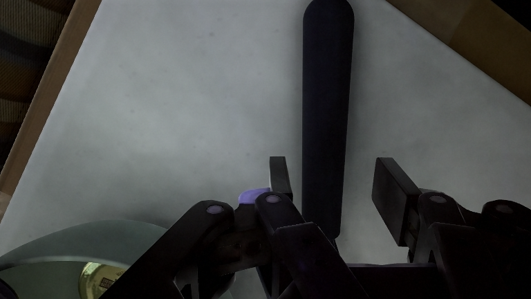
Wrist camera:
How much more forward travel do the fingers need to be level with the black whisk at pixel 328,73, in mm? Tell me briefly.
Still 19 millimeters.
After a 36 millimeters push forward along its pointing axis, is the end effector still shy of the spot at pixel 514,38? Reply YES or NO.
YES.
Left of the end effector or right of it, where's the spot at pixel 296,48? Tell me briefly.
Left.
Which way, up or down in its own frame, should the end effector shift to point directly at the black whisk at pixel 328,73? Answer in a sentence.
The gripper should go up.
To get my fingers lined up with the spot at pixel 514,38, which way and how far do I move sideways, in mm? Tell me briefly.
Something like 126 millimeters to the right.
